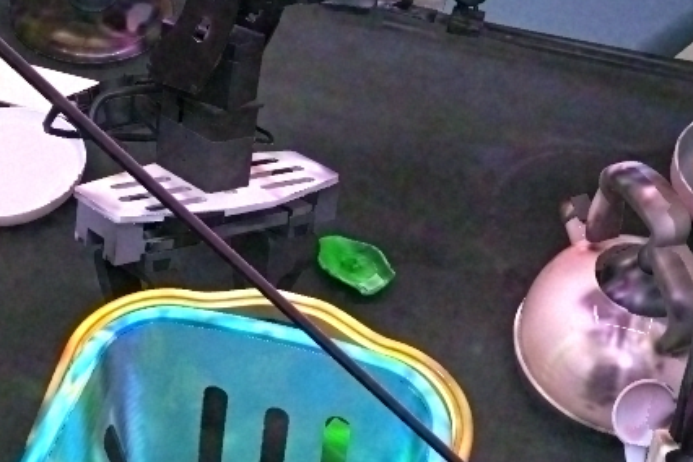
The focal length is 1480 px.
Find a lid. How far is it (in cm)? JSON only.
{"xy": [124, 26], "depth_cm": 102.6}
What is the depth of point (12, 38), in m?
1.033
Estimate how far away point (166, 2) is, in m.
1.051
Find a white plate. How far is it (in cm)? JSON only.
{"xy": [41, 168], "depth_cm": 94.6}
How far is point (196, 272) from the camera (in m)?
0.896
